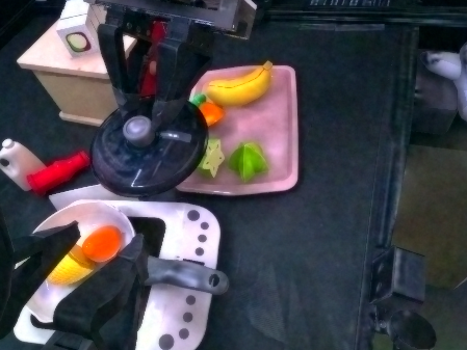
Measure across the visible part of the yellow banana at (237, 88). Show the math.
Real span ≈ 8.6 cm
Opposite edges: (210, 99), (271, 77)
Apparent span = sqrt((271 - 210)^2 + (99 - 77)^2) = 65 px
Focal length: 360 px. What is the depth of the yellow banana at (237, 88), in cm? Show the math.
Depth = focal length * real span / apparent span = 360 * 8.6 / 65 = 47.6 cm
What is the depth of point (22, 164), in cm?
44.8
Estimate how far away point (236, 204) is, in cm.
40.9
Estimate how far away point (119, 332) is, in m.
0.18
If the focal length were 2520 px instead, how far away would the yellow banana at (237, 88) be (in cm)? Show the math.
Depth = focal length * real span / apparent span = 2520 * 8.6 / 65 = 333.4 cm
